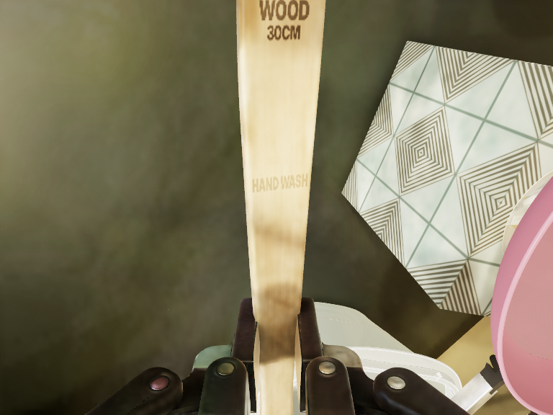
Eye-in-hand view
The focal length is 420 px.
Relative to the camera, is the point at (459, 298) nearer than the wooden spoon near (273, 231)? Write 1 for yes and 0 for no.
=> 0
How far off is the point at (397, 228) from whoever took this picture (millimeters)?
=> 235 mm.
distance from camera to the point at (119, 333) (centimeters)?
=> 31.8 cm.
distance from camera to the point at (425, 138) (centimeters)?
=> 23.0 cm.
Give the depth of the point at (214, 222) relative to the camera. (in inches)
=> 11.6 in.
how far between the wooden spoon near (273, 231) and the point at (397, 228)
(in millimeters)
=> 124 mm.
